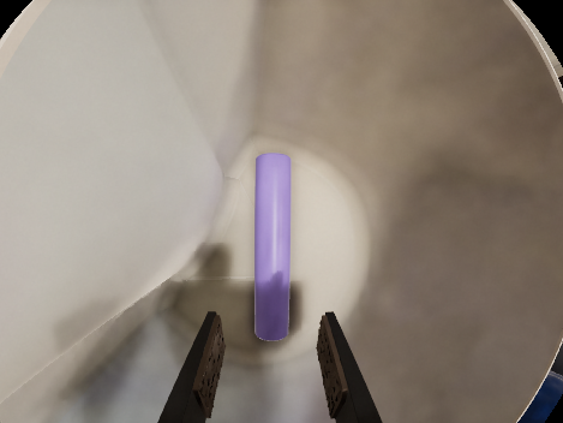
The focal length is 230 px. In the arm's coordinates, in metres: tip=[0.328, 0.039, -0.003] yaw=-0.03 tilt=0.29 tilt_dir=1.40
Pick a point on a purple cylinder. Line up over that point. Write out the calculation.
Purple cylinder: at (271, 237)
Spot straight below the gripper: (267, 288)
Offset right in the image ≈ 0.005 m
Offset up in the image ≈ 0.044 m
Image right, in the arm's axes = (cos(yaw), sin(yaw)) = (cos(-0.03), sin(-0.03)) = (1.000, -0.030)
Image up, in the arm's axes = (-sin(yaw), cos(yaw)) = (0.030, 1.000)
Move = offset right × image right + offset up × image up = 0.005 × (1.000, -0.030) + 0.044 × (0.030, 1.000) = (0.006, 0.044) m
Goal = tip + move = (0.328, 0.039) + (0.006, 0.044) = (0.334, 0.083) m
Distance to move = √(0.006² + 0.044²) = 0.044 m
Lined up before the move (within 0.02 m)? 0.044 ≥ 0.02, so no
